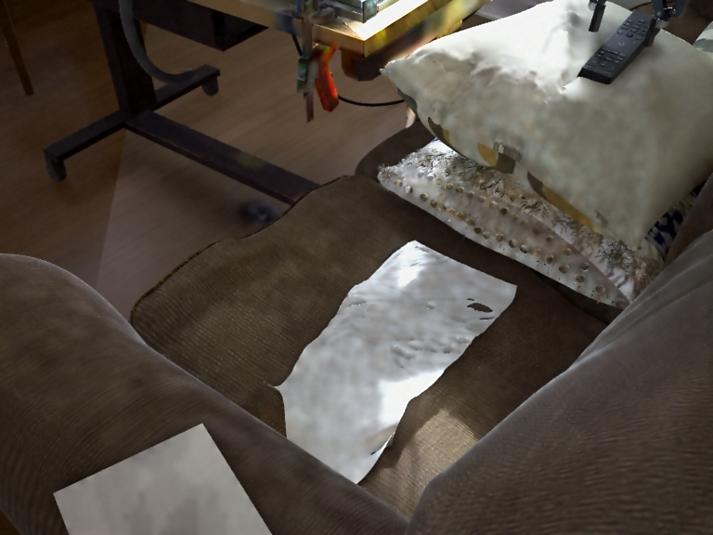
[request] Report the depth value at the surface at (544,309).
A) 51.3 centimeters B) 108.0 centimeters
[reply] B
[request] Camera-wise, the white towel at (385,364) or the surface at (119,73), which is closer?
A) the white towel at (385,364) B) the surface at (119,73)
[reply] A
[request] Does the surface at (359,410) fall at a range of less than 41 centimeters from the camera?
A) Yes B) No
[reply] B
